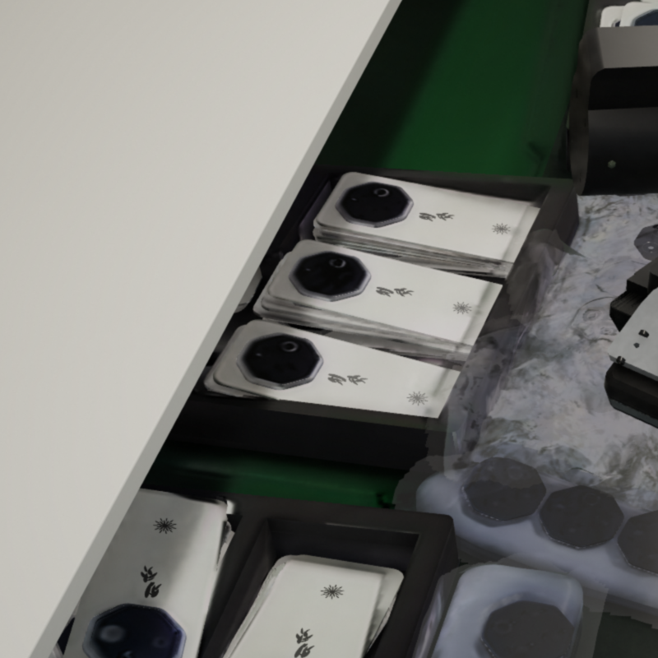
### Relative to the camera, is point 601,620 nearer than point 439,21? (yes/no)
Yes.

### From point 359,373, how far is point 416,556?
About 192 millimeters.

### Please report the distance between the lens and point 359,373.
About 1159 millimeters.

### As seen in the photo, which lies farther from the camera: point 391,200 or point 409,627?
Point 391,200.

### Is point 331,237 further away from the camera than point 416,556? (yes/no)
Yes.

